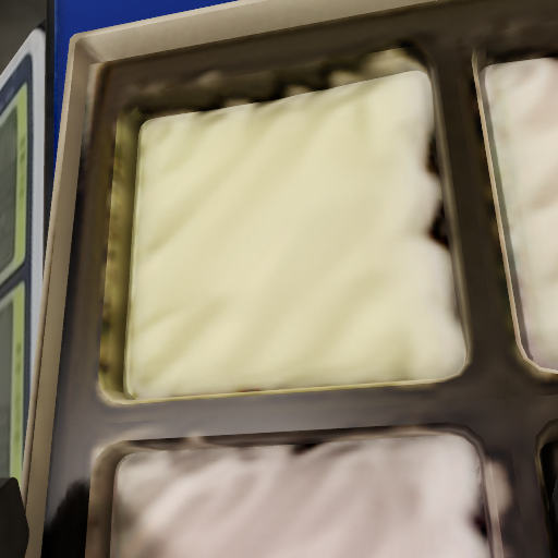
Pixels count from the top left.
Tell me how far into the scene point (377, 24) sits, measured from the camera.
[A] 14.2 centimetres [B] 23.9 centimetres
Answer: A
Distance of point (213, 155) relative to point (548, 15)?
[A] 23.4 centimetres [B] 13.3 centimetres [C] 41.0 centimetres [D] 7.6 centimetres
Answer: D
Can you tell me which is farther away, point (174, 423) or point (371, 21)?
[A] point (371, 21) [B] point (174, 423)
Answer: A
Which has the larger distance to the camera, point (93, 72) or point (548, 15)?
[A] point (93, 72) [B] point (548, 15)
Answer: A
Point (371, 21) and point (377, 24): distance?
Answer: 0.2 centimetres
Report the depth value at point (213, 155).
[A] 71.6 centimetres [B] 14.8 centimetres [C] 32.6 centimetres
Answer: B
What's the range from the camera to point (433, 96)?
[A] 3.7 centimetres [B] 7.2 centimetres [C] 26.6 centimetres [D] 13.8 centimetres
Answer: D
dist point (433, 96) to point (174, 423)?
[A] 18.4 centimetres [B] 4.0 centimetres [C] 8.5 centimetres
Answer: C
